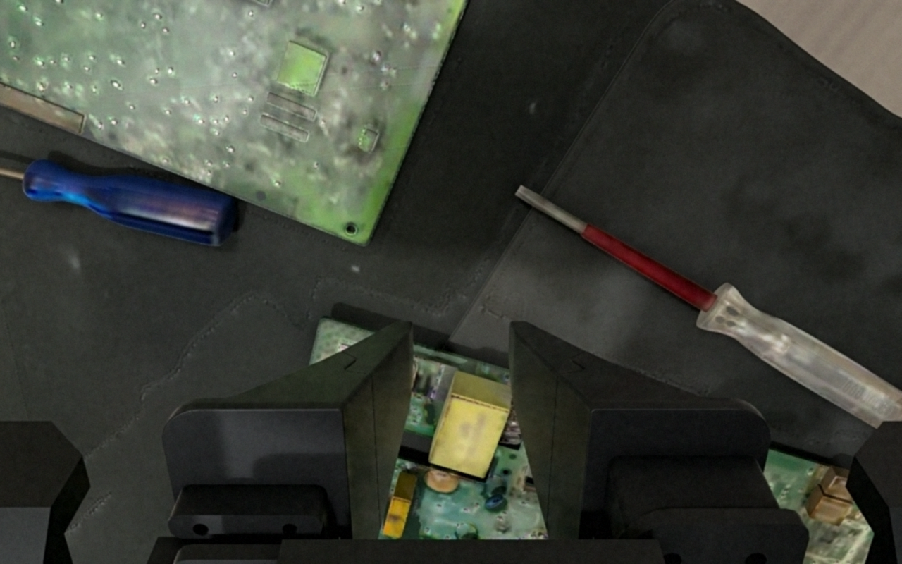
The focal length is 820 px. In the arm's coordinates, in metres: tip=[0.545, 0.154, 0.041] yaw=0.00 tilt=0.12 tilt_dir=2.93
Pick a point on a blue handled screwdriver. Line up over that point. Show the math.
Blue handled screwdriver: pixel (102, 197)
Spot straight below the gripper: (481, 243)
Gap right in the image ≈ -0.112 m
Gap up in the image ≈ 0.015 m
Image right, in the arm's axes = (cos(yaw), sin(yaw)) = (cos(0.00), sin(0.00)) = (1.000, 0.000)
Image up, in the arm's axes = (-sin(yaw), cos(yaw)) = (0.000, 1.000)
Move = gap right × image right + gap up × image up = -0.112 × (1.000, 0.000) + 0.015 × (0.000, 1.000) = (-0.112, 0.015) m
Target = tip + move = (0.545, 0.154) + (-0.112, 0.015) = (0.433, 0.169) m
Length of the move = √((-0.112)² + 0.015²) = 0.113 m
Lined up already (within 0.02 m)? 0.113 ≥ 0.02, so no
